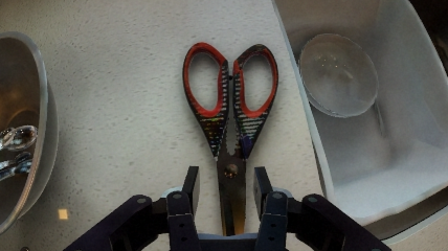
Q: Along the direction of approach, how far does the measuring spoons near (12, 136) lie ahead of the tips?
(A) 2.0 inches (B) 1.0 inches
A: B
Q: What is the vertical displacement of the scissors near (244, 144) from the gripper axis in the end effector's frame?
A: up: 0.4 inches
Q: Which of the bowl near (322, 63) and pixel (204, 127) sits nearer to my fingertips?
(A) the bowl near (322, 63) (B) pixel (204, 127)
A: B
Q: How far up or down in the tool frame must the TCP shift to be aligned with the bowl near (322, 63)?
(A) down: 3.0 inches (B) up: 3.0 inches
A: B
